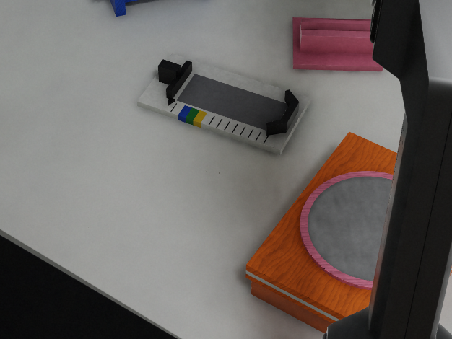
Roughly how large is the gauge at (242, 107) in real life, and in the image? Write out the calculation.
True span ≈ 16.9 cm
Edges: (154, 77), (296, 126)
Span in pixels = sqrt((296 - 154)^2 + (126 - 77)^2) = 150 px
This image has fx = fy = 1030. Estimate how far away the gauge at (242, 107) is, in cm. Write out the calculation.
Distance = focal length * true span / span in pixels = 1030 * 16.9 / 150 = 116.0 cm
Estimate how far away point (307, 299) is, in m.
0.897
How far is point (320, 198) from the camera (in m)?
0.962
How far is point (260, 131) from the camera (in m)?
1.081
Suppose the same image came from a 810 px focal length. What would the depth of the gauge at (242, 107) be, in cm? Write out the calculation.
Distance = focal length * true span / span in pixels = 810 * 16.9 / 150 = 91.3 cm
